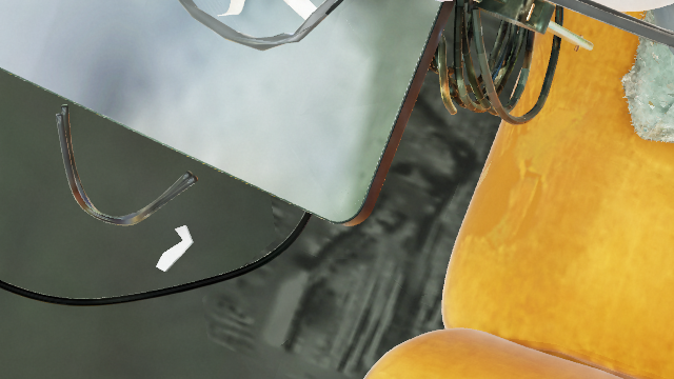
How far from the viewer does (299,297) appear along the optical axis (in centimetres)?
244.2

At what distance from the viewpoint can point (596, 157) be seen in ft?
6.14

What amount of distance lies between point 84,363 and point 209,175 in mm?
225

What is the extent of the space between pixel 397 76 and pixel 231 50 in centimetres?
11.9

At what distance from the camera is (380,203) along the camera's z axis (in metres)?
2.42

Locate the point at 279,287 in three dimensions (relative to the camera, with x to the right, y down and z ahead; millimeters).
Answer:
(-55, 94, 2451)

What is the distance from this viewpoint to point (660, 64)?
6.054ft

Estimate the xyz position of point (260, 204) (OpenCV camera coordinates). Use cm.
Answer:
(-7.3, 1.5, 246.8)

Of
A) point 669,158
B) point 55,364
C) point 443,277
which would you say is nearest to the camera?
point 669,158

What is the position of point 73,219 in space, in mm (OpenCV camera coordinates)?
(-261, 30, 2551)

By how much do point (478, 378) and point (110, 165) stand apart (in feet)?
2.71

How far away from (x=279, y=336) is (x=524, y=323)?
587mm

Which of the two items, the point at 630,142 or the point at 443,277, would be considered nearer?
the point at 630,142

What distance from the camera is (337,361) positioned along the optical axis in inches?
95.23

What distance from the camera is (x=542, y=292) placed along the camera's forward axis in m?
1.88

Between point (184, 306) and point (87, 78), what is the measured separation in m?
0.81

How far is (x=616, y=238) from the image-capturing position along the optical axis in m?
1.85

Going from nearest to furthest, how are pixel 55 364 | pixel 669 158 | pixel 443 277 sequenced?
pixel 669 158 → pixel 443 277 → pixel 55 364

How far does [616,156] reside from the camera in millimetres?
1862

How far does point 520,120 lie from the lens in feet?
5.59

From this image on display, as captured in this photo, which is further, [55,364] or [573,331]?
[55,364]

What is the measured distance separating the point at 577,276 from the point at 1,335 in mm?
872

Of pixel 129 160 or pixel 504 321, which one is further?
pixel 129 160
